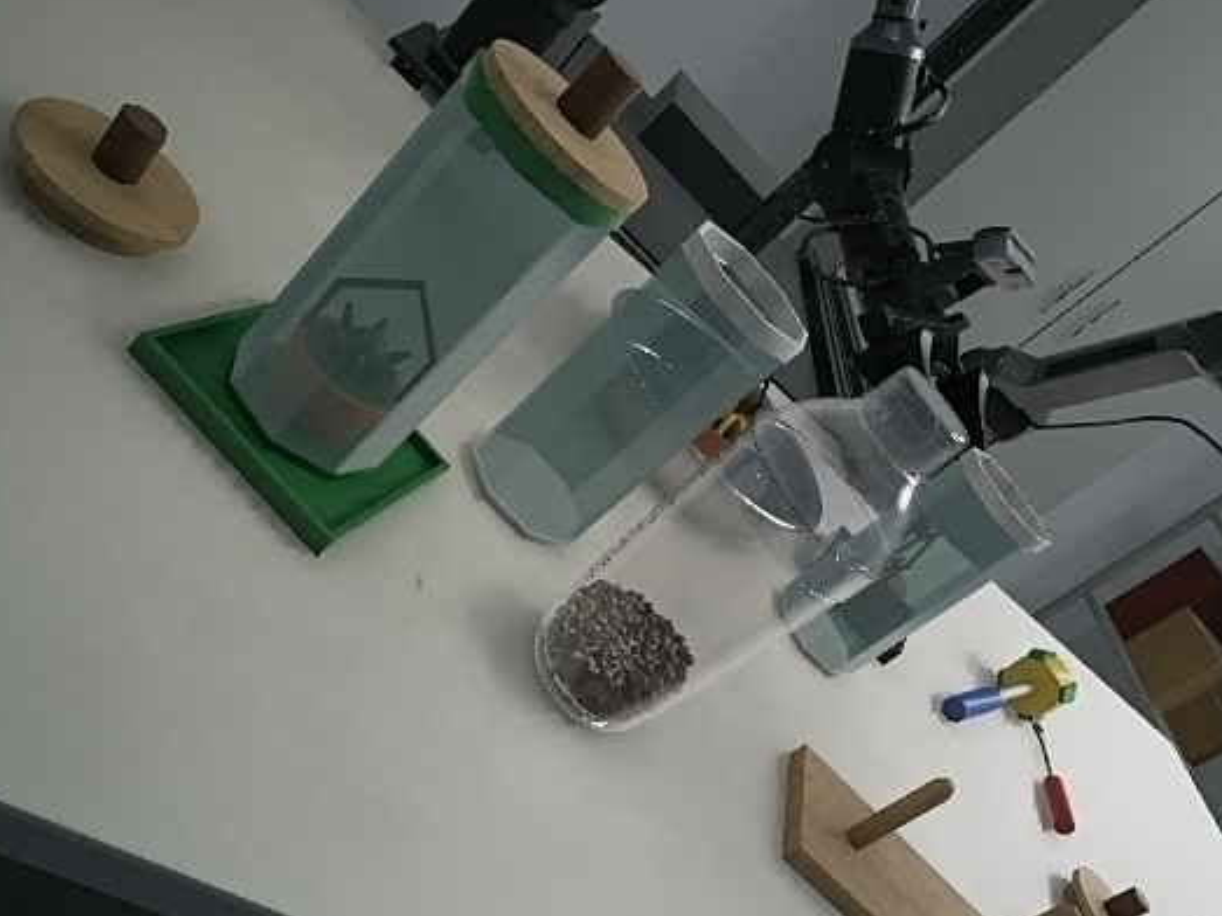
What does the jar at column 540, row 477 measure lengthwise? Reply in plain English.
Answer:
I'd say 19.6 centimetres.
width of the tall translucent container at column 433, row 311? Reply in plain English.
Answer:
I'd say 8.2 centimetres.
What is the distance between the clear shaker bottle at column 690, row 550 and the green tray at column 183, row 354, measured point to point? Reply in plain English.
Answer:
The distance is about 23.6 centimetres.
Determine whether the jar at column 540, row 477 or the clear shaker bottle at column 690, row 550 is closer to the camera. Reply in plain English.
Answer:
the clear shaker bottle
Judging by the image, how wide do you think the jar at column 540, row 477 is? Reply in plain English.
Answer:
Around 7.7 centimetres across.
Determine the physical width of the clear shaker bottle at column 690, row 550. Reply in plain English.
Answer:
I'd put it at 7.9 centimetres.
